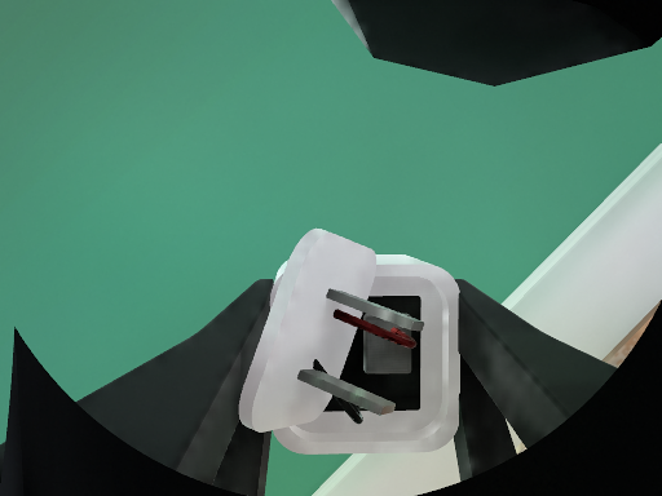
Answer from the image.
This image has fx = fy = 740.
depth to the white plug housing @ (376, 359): 0.124 m.
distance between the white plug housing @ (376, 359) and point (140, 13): 0.112 m.
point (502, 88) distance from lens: 0.186 m.
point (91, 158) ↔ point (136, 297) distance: 0.037 m.
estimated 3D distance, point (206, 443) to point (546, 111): 0.141 m.
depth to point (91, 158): 0.186 m.
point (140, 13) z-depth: 0.184 m.
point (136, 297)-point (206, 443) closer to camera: Point (206, 443).
